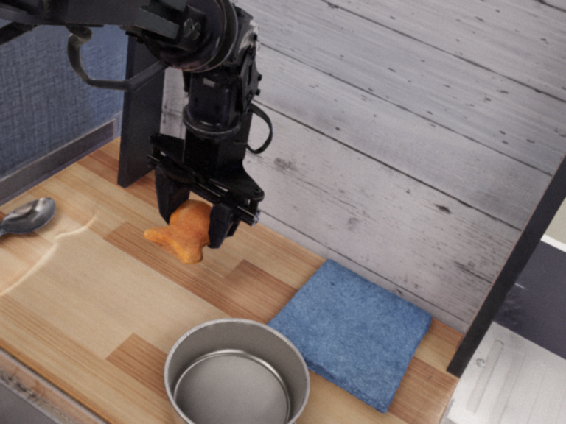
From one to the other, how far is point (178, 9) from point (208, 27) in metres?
0.03

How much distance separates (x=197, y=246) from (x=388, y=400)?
7.15 inches

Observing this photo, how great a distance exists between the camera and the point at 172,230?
50.9 cm

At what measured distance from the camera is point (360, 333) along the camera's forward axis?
54.4 centimetres

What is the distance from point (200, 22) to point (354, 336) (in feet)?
0.97

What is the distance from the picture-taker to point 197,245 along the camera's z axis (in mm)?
512

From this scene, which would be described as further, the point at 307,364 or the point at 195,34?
the point at 307,364

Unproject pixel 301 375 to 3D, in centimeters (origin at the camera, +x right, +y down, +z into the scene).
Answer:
(1.3, 11.5, 47.7)

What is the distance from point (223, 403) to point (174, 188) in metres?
0.16

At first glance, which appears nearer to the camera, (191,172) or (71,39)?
(71,39)

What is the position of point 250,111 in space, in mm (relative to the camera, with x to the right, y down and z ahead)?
(-24, -72, 488)

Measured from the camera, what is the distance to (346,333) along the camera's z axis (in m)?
0.54

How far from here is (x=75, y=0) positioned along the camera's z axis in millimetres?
155

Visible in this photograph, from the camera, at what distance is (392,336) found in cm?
55.0

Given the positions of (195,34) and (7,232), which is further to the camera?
(7,232)

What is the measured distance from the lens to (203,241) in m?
0.52

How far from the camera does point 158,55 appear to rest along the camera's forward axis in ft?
1.16
